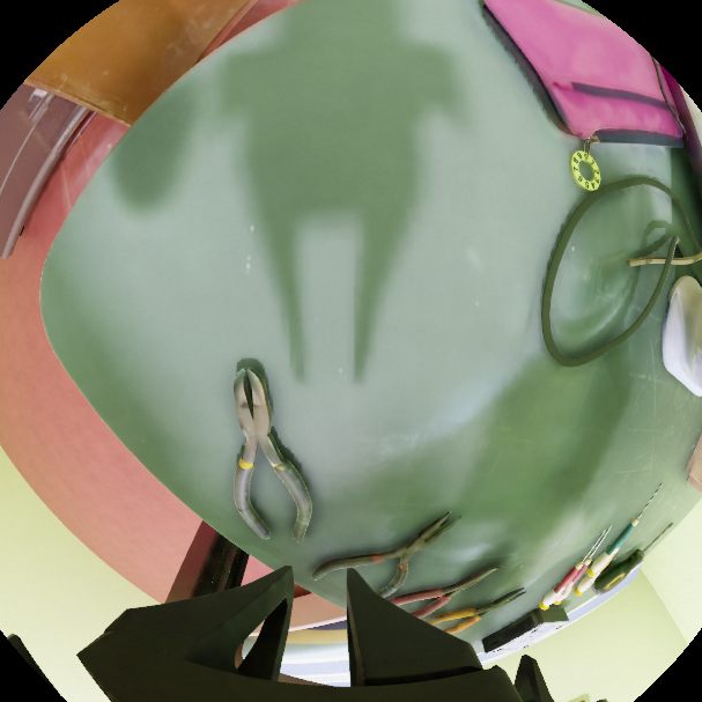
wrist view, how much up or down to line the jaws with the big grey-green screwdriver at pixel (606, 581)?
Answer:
7.1in down
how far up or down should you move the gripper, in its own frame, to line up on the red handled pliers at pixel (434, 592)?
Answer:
3.8in down
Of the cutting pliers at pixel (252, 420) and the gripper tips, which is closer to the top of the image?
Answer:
the cutting pliers at pixel (252, 420)
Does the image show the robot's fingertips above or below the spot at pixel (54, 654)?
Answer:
above
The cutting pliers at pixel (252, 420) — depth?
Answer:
5.3in
